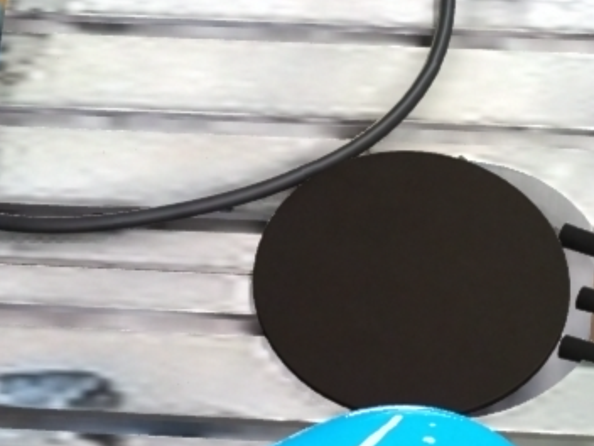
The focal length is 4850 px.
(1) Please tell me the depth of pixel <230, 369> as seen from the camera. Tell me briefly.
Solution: Around 1.51 m.
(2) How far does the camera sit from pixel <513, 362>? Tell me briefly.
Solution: About 1.50 m from the camera.
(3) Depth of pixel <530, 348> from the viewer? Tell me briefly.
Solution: Roughly 1.51 m.
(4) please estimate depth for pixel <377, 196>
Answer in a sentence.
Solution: I'd say 1.55 m.
